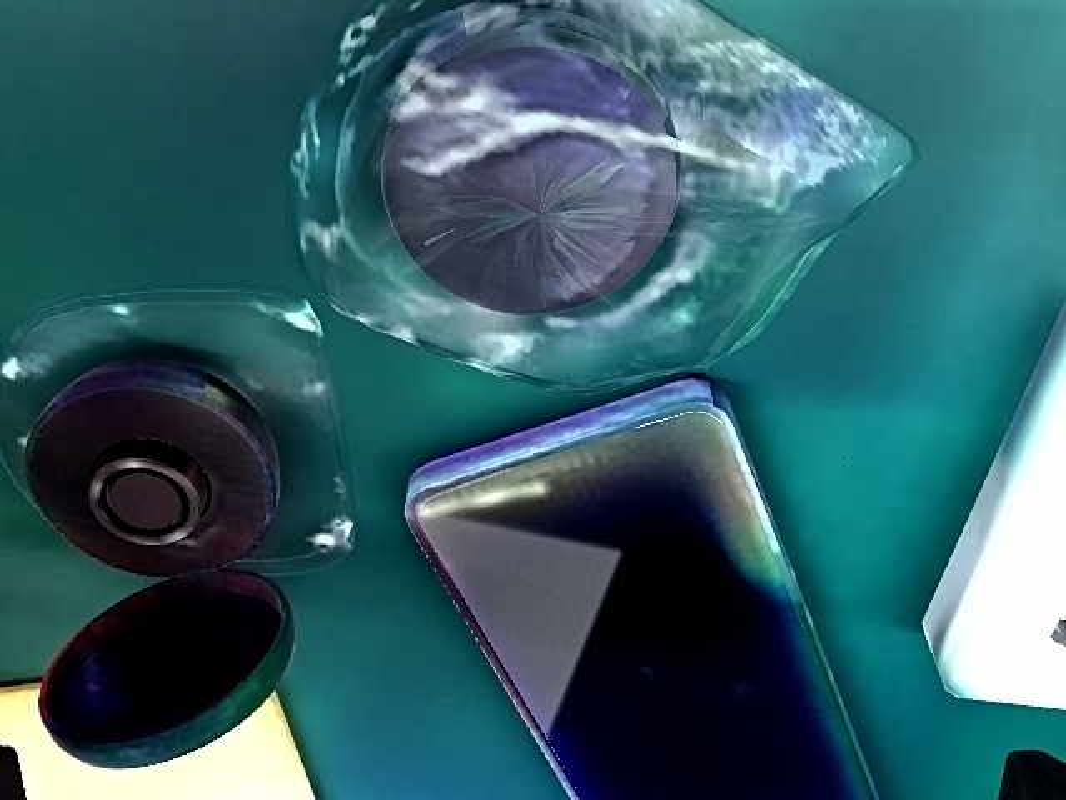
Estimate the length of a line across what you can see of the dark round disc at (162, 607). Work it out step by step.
Physical span: about 8.2 cm
Opposite edges: (148, 360), (172, 759)
Span in pixels = sqrt((172 - 148)^2 + (759 - 360)^2) = 400 px
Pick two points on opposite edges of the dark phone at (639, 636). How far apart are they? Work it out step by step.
Physical span: about 7.9 cm
Opposite edges: (504, 687), (796, 577)
Span in pixels = sqrt((796 - 504)^2 + (687 - 577)^2) = 312 px
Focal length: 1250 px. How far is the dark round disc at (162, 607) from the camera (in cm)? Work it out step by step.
Distance = focal length * physical span / span in pixels = 1250 * 8.2 / 400 = 25.6 cm
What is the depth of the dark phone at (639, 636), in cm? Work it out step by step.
Distance = focal length * physical span / span in pixels = 1250 * 7.9 / 312 = 31.7 cm
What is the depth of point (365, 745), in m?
0.348
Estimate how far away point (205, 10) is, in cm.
23.3
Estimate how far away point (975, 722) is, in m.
0.343
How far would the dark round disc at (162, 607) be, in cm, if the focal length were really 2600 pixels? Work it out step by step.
Distance = focal length * physical span / span in pixels = 2600 * 8.2 / 400 = 53.3 cm
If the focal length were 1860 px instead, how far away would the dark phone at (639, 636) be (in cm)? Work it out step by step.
Distance = focal length * physical span / span in pixels = 1860 * 7.9 / 312 = 47.1 cm
